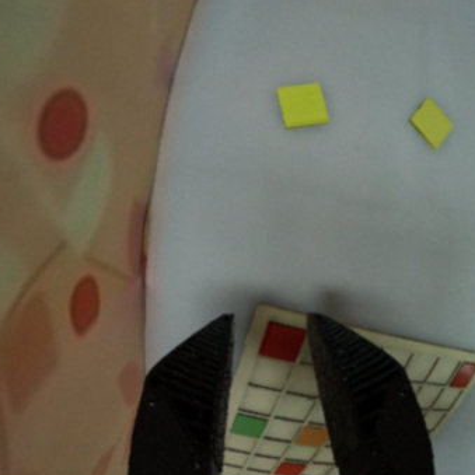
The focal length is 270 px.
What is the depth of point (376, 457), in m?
0.056
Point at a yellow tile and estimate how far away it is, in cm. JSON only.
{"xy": [436, 128], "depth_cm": 12.4}
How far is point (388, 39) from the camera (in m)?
0.113
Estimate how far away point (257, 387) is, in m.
0.181
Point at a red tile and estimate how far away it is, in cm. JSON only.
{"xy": [283, 348], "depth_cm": 16.9}
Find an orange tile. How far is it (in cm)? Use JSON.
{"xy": [314, 437], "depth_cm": 19.1}
